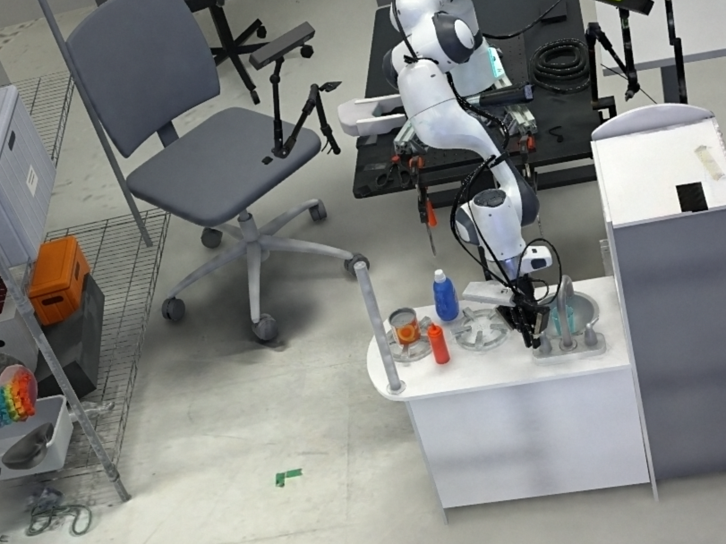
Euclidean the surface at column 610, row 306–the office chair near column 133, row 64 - 5.6 feet
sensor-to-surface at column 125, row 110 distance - 11.8 feet
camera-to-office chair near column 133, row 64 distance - 11.9 feet
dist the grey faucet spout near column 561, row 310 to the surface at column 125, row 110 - 5.4 feet
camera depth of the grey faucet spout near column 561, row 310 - 8.4 feet
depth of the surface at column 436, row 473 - 9.2 feet
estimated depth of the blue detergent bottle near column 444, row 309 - 9.1 feet
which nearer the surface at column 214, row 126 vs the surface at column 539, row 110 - the surface at column 539, row 110
